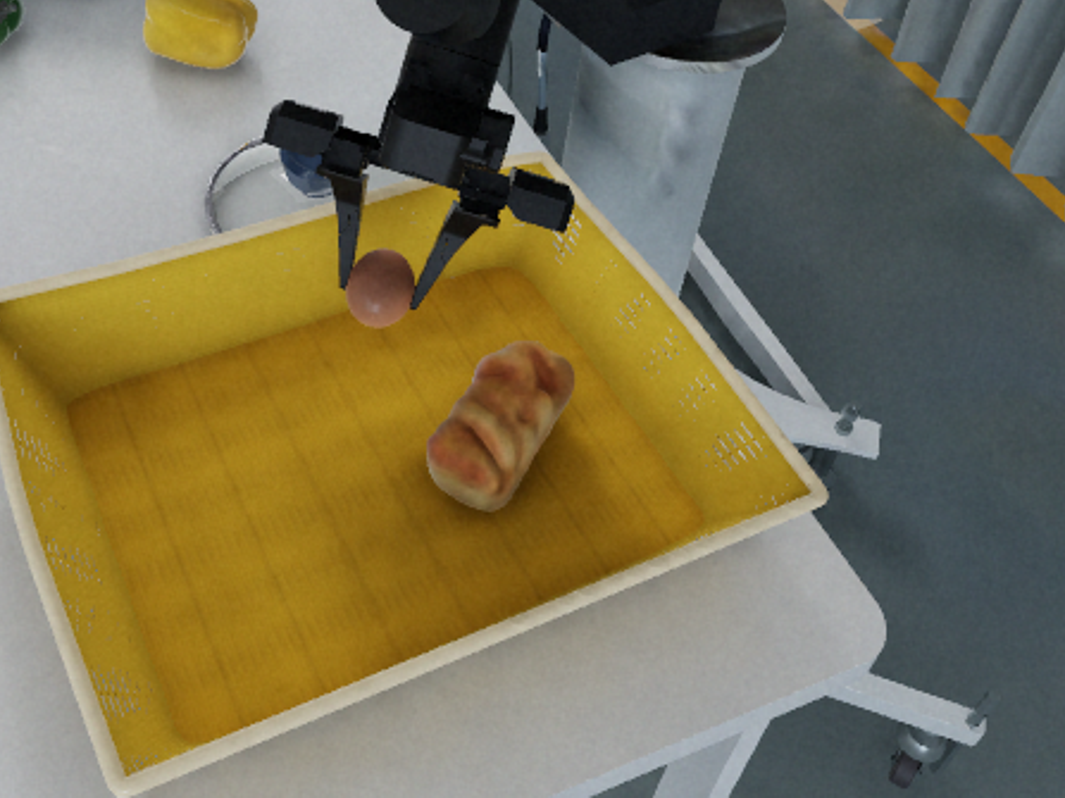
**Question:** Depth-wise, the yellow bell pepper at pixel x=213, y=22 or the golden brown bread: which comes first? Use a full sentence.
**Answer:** Of the yellow bell pepper at pixel x=213, y=22 and the golden brown bread, the camera is closer to the golden brown bread.

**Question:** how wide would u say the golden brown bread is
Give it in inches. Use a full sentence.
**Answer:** The breadth of the golden brown bread is about 2.2 inches.

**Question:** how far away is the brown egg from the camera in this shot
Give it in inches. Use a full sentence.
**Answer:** From where the picture was taken, the brown egg is about 29.0 inches away.

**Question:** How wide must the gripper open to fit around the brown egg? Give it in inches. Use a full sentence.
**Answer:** The span of the brown egg from edge to edge is 1.5 inches.

